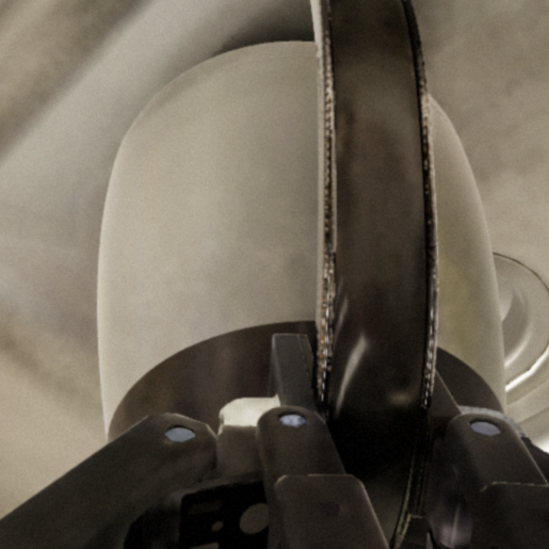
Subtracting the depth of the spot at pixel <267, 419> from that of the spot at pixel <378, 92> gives 2.8 cm.
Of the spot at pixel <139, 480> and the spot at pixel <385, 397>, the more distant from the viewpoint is the spot at pixel <385, 397>.
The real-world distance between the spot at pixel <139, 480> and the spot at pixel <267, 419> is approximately 2.7 cm.
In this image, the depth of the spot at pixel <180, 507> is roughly 11.3 cm.
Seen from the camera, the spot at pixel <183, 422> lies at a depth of 12.0 cm.
